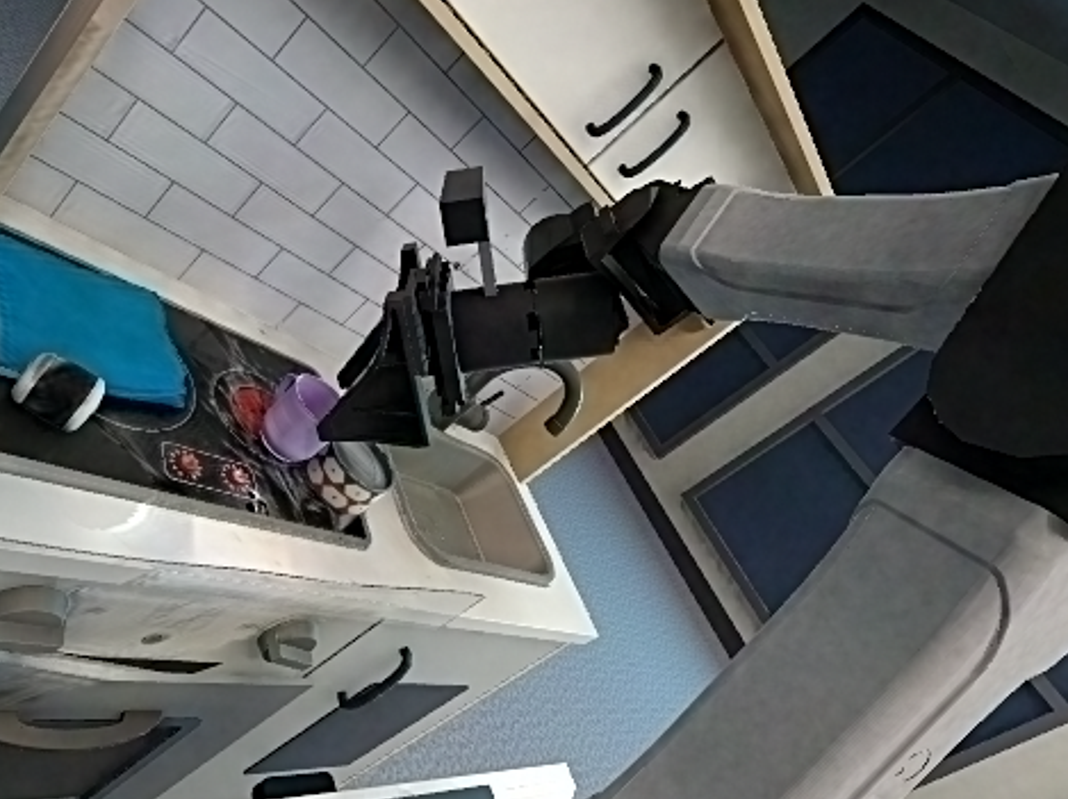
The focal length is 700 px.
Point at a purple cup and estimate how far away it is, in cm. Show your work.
Location: (297, 435)
Edge pixels: (286, 459), (311, 376)
Span in pixels = sqrt((311 - 286)^2 + (459 - 376)^2) = 87 px
True span: about 6.4 cm
Depth = focal length * true span / span in pixels = 700 * 6.4 / 87 = 51.5 cm
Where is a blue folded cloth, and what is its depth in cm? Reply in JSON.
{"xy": [117, 351], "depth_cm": 43.1}
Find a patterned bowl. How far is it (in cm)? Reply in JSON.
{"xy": [333, 472], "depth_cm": 50.8}
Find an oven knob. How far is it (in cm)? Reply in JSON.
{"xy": [19, 627], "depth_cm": 35.5}
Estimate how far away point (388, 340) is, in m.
0.43
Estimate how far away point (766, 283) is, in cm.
34.1
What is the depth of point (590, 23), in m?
0.45
